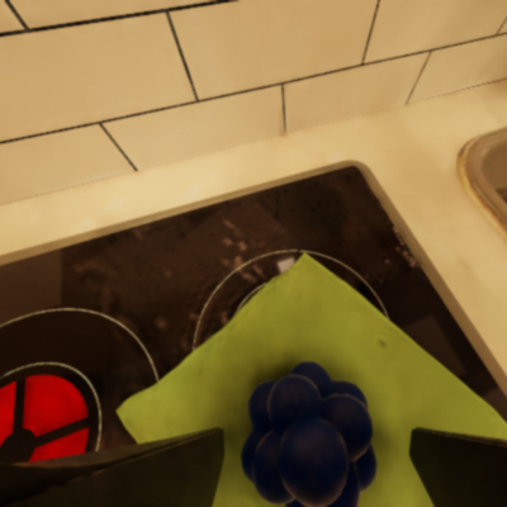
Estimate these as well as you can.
For pointing straight at the spot at pixel x=194, y=0, is the needed shift up or down in the camera frame?
=> In the gripper's camera frame, the direction toward the spot at pixel x=194, y=0 is up.
What is the lateral distance, with direction, from the gripper tips to the spot at pixel x=99, y=147 (centimetres)? Roughly is fine.
=> With respect to the gripper tips, the lateral displacement of the spot at pixel x=99, y=147 is 11 centimeters left.
If you want to line up with the spot at pixel x=194, y=0, is it a left or a right move?
=> To line up with the spot at pixel x=194, y=0, the gripper must shift left.
